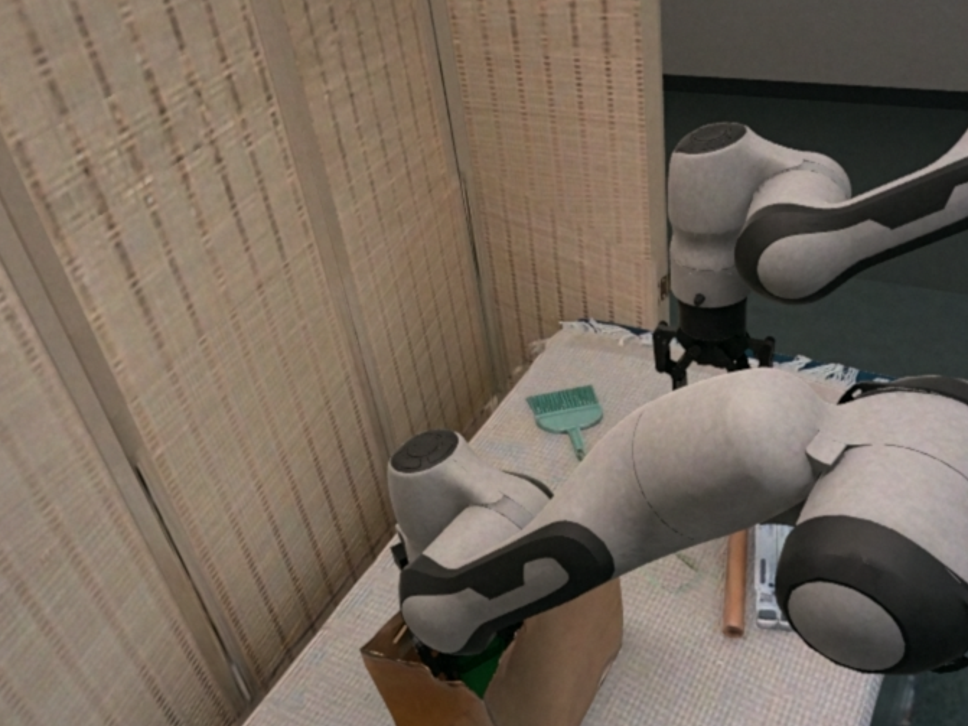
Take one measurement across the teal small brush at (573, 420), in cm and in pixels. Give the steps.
True span ~ 10.5 cm
Edge pixels: (548, 431), (602, 409)
Span in pixels = sqrt((602 - 548)**2 + (431 - 409)**2) = 58 px
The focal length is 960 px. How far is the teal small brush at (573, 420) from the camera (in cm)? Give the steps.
Depth = focal length * true span / span in pixels = 960 * 10.5 / 58 = 173.8 cm
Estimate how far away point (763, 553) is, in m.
1.368
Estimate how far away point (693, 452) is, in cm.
62.4
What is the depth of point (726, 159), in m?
0.918
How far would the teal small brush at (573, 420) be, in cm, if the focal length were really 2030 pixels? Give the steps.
Depth = focal length * true span / span in pixels = 2030 * 10.5 / 58 = 367.5 cm
